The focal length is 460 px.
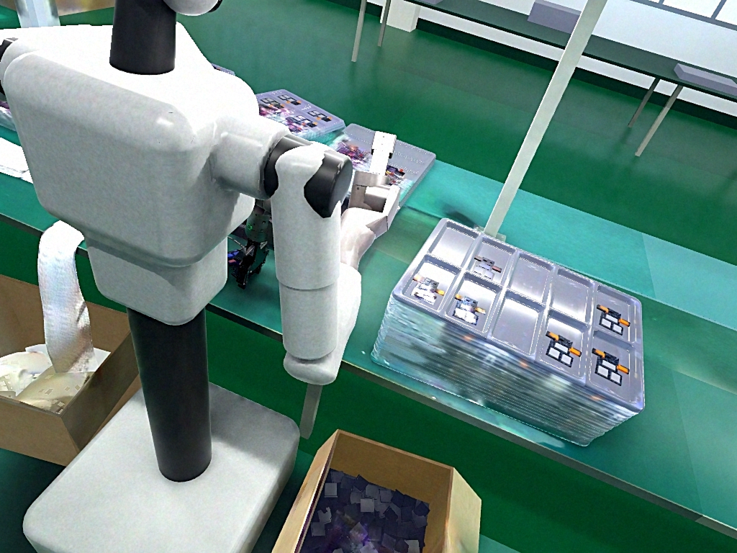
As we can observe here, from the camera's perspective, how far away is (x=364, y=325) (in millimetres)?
1065

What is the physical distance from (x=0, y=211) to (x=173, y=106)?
2.937 ft

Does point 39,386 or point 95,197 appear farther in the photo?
point 39,386

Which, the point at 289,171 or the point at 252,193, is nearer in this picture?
the point at 289,171

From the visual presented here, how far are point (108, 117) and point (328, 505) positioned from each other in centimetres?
122.1

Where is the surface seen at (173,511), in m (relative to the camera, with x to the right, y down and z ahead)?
(-0.461, 0.557, 1.097)

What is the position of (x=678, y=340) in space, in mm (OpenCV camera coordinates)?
(845, 174, 1262)

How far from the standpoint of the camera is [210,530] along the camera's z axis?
108.3cm

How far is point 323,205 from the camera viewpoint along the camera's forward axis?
54.9cm

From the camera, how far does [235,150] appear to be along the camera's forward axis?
0.547m

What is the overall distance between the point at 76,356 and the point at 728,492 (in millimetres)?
1573

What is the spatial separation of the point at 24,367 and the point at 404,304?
1159 mm

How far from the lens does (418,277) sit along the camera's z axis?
3.077 ft

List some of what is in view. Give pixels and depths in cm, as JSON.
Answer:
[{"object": "stacked clear tray", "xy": [576, 392], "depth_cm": 81.9}, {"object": "circuit board", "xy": [462, 309], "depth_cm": 89.7}, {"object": "cardboard box", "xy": [407, 478], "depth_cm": 138.9}]

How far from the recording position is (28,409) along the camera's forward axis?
46.17 inches

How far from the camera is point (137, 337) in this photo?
31.79 inches

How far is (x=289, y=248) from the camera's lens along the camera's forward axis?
0.588m

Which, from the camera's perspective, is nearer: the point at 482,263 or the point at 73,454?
the point at 482,263
